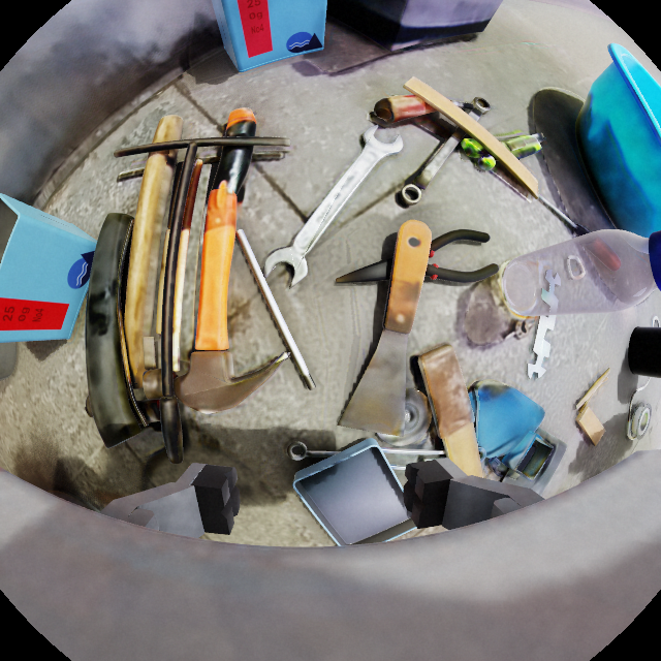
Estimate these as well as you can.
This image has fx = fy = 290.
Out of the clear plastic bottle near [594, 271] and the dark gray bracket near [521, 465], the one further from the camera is the dark gray bracket.
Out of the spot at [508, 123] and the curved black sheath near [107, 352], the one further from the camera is the spot at [508, 123].
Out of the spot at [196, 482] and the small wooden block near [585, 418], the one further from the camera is the small wooden block near [585, 418].
